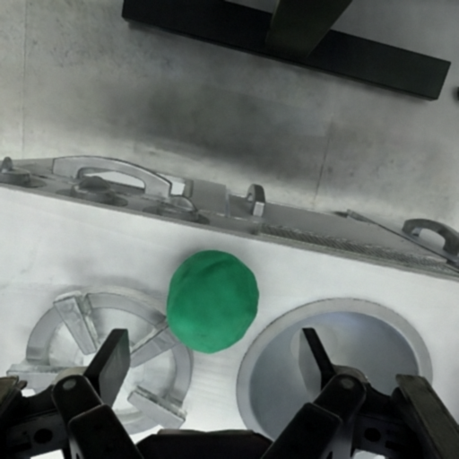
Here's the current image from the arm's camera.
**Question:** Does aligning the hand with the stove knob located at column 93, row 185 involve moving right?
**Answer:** no

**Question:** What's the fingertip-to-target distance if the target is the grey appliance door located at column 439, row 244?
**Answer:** 15.8 in

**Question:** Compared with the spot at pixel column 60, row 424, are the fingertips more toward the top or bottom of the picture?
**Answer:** top

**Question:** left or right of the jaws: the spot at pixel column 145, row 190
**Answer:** left

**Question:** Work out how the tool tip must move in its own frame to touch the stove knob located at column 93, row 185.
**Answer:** left: 4.3 in / up: 2.5 in / forward: 4.9 in

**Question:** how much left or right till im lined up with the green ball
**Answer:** right: 0.1 in

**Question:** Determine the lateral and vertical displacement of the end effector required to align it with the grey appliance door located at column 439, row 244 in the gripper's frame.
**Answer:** right: 11.6 in / down: 1.2 in

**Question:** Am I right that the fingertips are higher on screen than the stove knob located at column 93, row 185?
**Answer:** no

